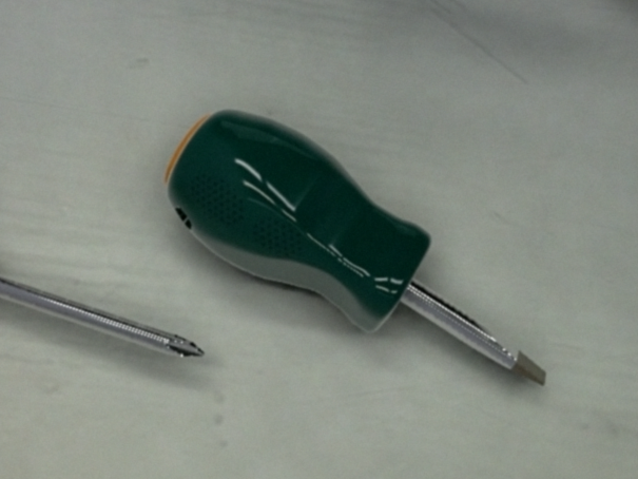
Where along the depth axis is the spot at (203, 136), counting from the camera?
Around 0.187 metres.
Give me the depth of the green stubby screwdriver at (229, 199).
The green stubby screwdriver at (229, 199) sits about 0.182 metres away.
How far into the scene is the spot at (4, 442), counting from the camera?
Looks like 0.193 metres.
Distance of the spot at (319, 294) from the lens?
0.208 metres.
From the camera, how far is the spot at (458, 356)?
Close to 0.202 metres.
If I'm looking through this camera, how far away is the spot at (414, 202)?
Estimated at 0.218 metres.
